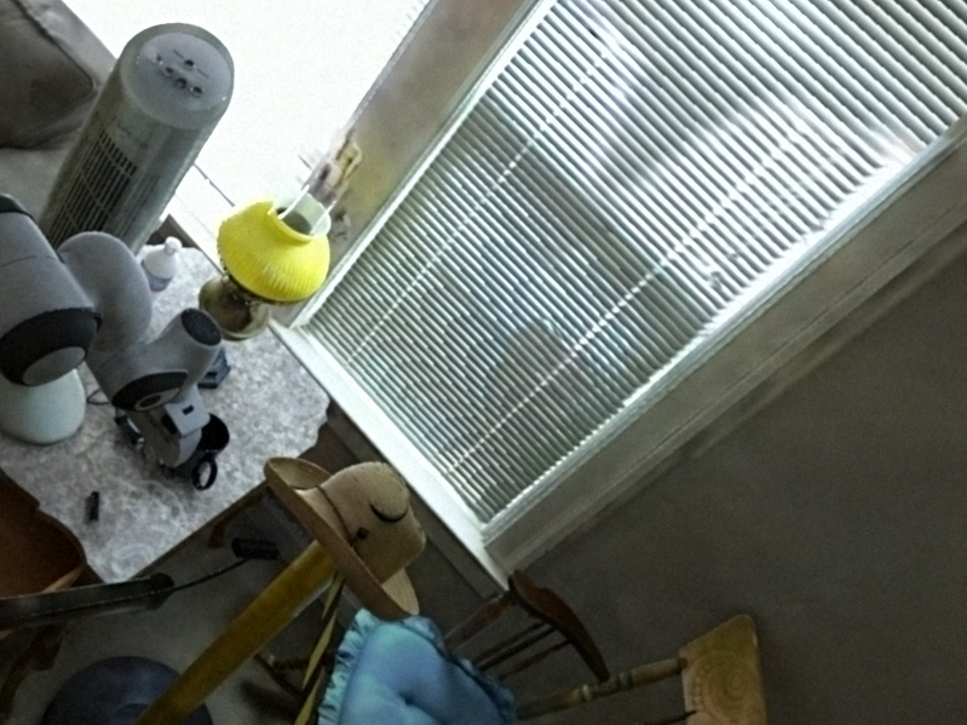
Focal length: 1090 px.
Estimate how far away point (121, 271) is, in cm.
120.8
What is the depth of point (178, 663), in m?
2.277
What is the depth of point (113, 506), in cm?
178.9
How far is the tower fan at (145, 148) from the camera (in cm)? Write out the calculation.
True span ~ 15.1 cm
Endpoints: (86, 117), (189, 171)
Apparent span = sqrt((189 - 86)**2 + (171 - 117)**2) = 116 px
Distance = focal length * true span / apparent span = 1090 * 15.1 / 116 = 141.9 cm
